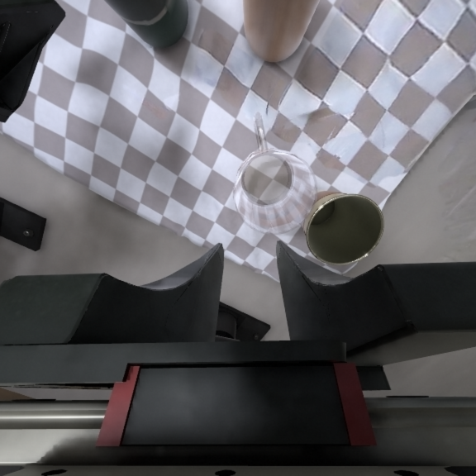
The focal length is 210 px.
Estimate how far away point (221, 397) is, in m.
0.026
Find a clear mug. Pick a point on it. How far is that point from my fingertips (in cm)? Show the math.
Where the fingertips would meet: at (248, 239), depth ≈ 14.4 cm
Clear mug: at (285, 197), depth ≈ 29.7 cm
Ahead = object depth - fingertip depth = 29.7 - 14.4 = 15.3 cm
Right of the fingertips ≈ 5.3 cm
Down from the fingertips ≈ -5.8 cm
Distance = √(ahead² + right² + down²) = √(15.3² + 5.3² + (-5.8)²) = 17.2 cm
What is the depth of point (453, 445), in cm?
2.6
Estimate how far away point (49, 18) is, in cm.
13.8
